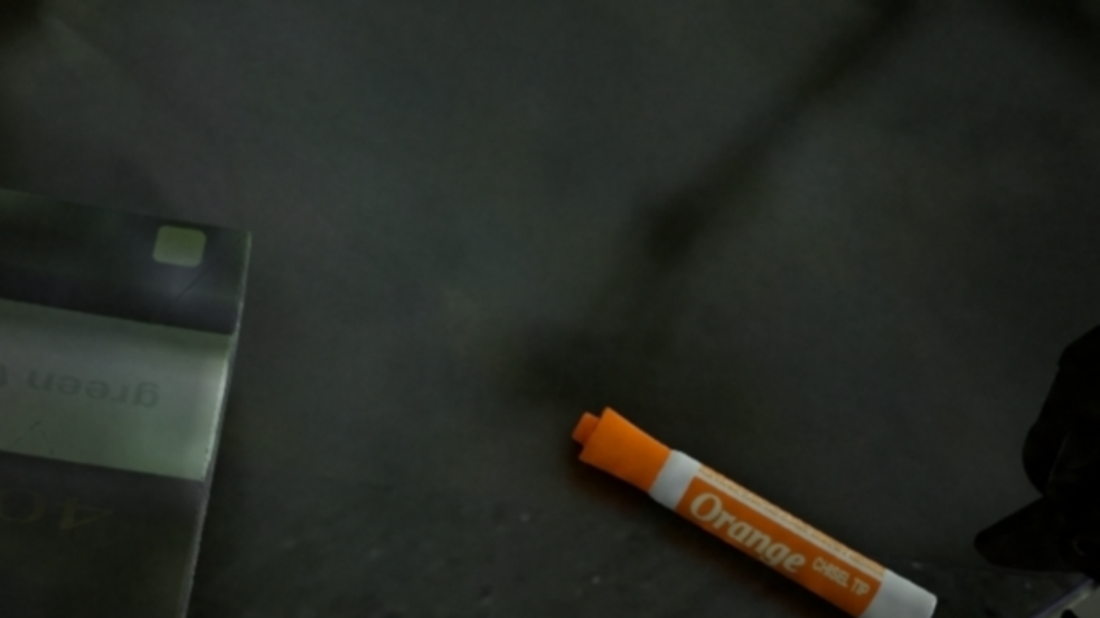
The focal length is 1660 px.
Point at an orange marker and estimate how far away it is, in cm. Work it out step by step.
Pixel: (741, 511)
Endpoints: (779, 571), (807, 524)
Size in the image = sqrt((807 - 779)^2 + (571 - 524)^2) = 55 px
Real size: about 1.7 cm
Distance = focal length * real size / size in the image = 1660 * 1.7 / 55 = 51.3 cm
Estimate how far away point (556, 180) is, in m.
0.57
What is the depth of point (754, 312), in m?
0.56
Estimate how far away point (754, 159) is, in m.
0.59
